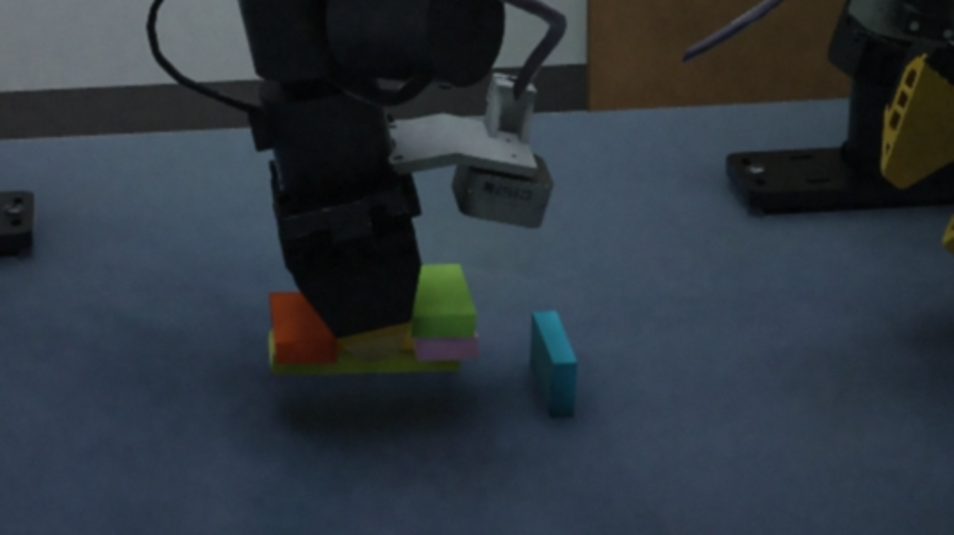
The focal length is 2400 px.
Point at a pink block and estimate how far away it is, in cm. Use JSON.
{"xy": [439, 345], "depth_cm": 115.9}
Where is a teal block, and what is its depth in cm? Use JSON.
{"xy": [553, 373], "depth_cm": 116.8}
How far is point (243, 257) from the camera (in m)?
1.377
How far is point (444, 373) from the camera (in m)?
1.228
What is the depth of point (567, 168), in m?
1.507
